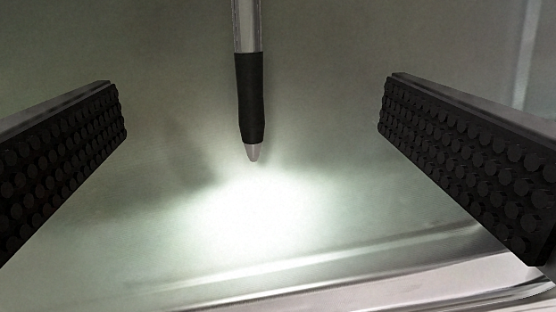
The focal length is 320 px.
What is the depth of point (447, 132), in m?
0.077
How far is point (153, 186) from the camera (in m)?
0.162
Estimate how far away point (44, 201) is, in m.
0.071
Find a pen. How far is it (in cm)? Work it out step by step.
Location: (251, 55)
Edge pixels: (234, 42), (261, 41)
Size in the image = √((261 - 234)² + (42 - 41)²) = 27 px
Physical size ≈ 1.1 cm
Distance from the camera = focal length × physical size / size in the image = 320 × 1.1 / 27 = 13.0 cm
